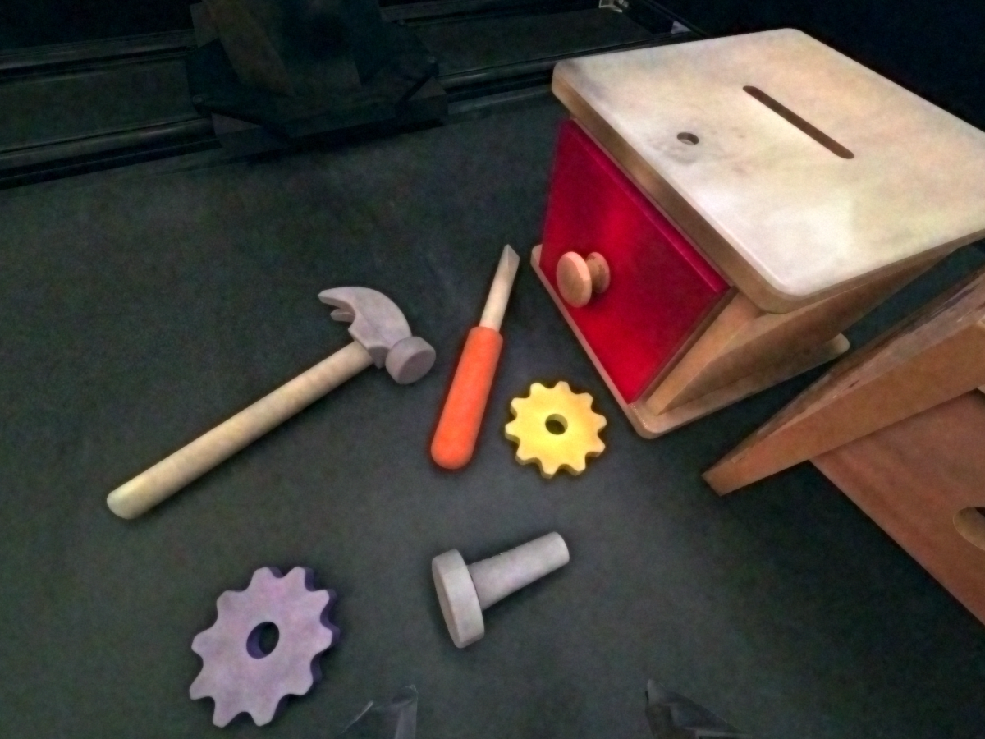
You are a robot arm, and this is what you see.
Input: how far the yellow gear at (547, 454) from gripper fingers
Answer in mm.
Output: 96 mm
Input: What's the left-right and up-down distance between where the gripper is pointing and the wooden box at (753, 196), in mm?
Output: 76 mm to the right, 154 mm up
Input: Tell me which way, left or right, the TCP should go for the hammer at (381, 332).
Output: left
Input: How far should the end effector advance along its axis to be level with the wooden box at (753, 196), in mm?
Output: 18 mm
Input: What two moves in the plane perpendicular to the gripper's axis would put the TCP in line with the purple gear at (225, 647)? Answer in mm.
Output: 116 mm to the left, 11 mm down
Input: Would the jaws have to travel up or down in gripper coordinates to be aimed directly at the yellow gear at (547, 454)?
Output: up
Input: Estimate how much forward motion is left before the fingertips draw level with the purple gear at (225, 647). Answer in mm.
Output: 33 mm
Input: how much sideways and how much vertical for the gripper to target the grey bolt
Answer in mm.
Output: 17 mm to the left, 12 mm up
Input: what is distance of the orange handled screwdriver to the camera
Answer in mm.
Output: 196 mm
